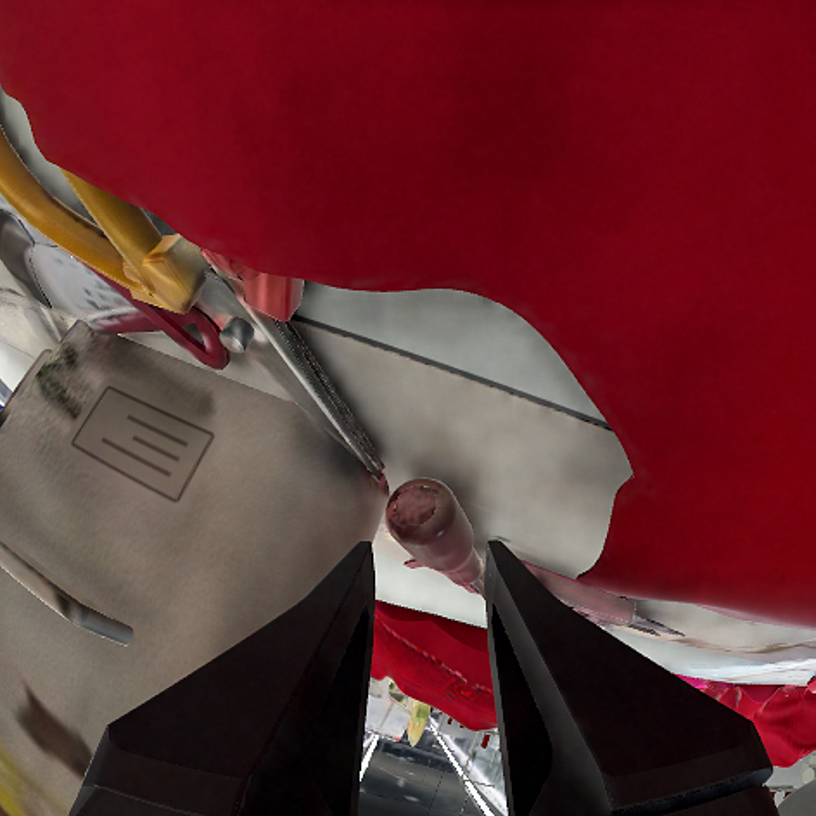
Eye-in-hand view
How far does the arm still need to advance before the fingertips are even with the orange handled scissors (millimeters)?
=> Close to 6 mm.
How far does the arm still need to advance before the fingertips are even with the reddish tool handle at pixel (414, 510) (millimeters)?
=> Close to 24 mm.
How far does the arm still need to advance before the fingertips are even with point (12, 230) (millimeters)?
=> Close to 38 mm.
How far does the arm still need to advance before the fingertips are even with point (301, 564) (millimeters)?
=> Close to 8 mm.
How far does the arm still need to advance before the fingertips are even with point (446, 533) (millimeters)?
=> Close to 20 mm.
Which direction, up or down in its own view, must the hand go to point right at the orange handled scissors?
=> The gripper should go up.
With respect to the gripper, is the orange handled scissors located on the left or on the right?
=> Left!
